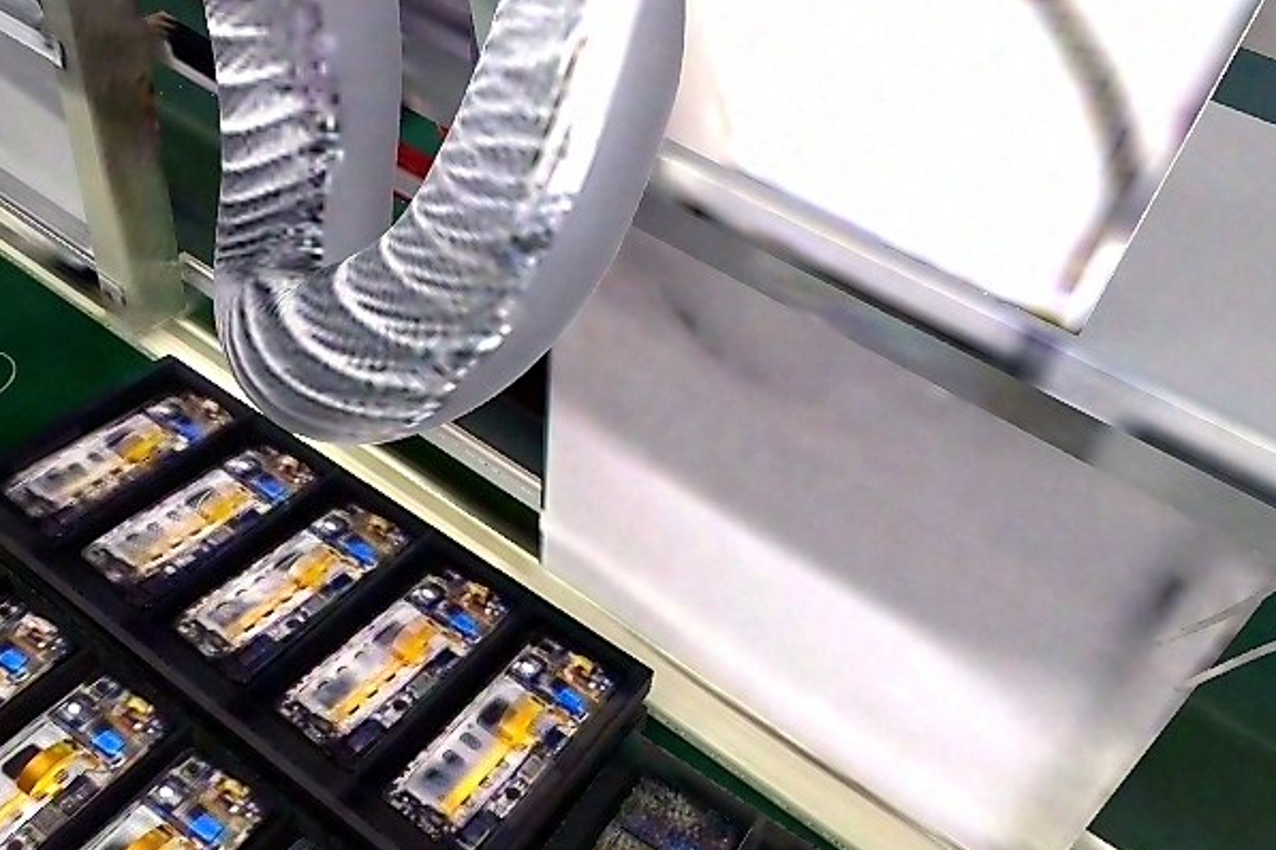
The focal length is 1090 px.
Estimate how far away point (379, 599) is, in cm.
77.4
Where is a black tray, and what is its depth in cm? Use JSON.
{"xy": [242, 705], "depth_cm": 68.6}
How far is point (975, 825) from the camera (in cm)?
69.0
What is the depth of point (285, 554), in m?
0.79
